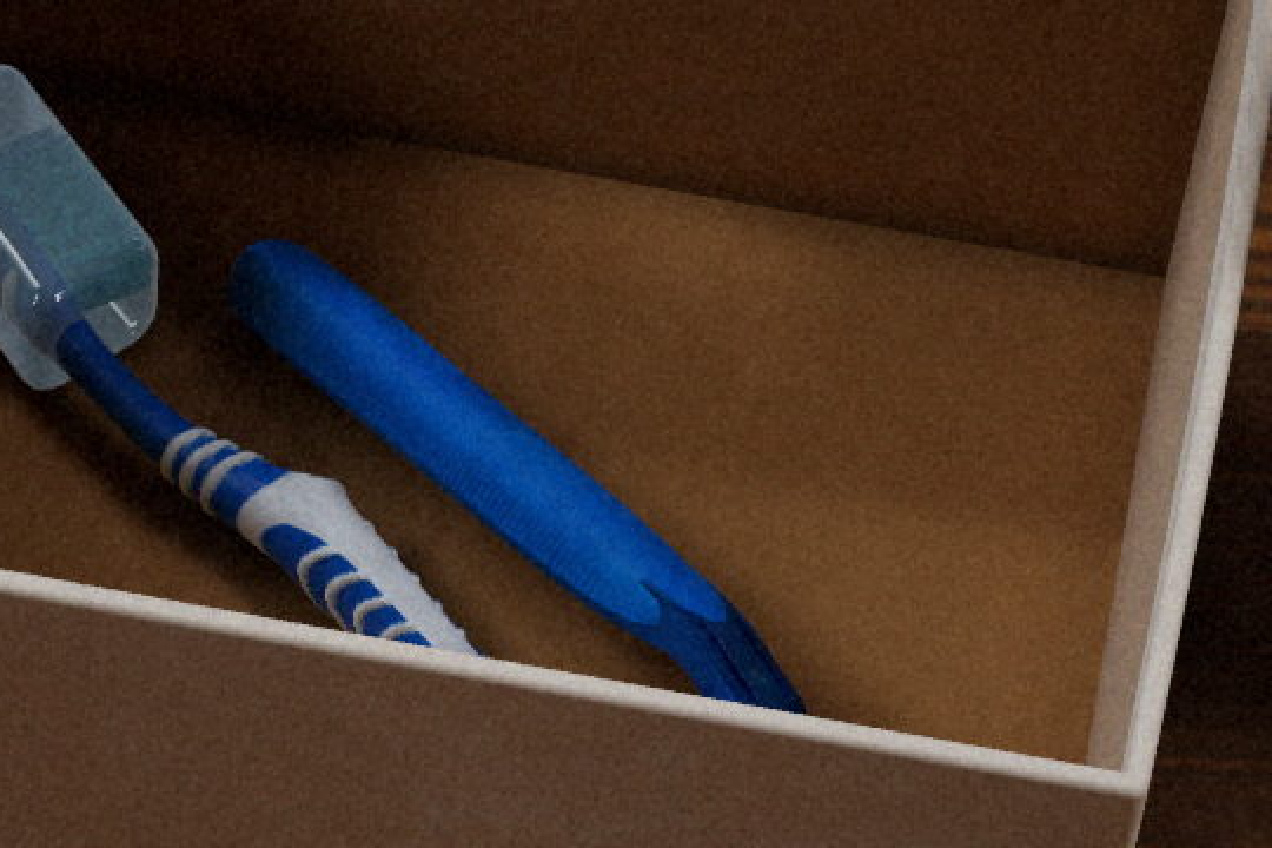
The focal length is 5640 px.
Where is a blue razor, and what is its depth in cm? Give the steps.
Location: (309, 288)
Opposite edges: (488, 527), (554, 447)
Size in pixels = √((554 − 488)² + (527 − 447)²) = 104 px
Actual size ≈ 1.2 cm
Depth = focal length × actual size / size in pixels = 5640 × 1.2 / 104 = 65.1 cm
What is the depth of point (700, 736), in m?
0.514
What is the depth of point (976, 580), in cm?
66.7
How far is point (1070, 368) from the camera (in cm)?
69.4
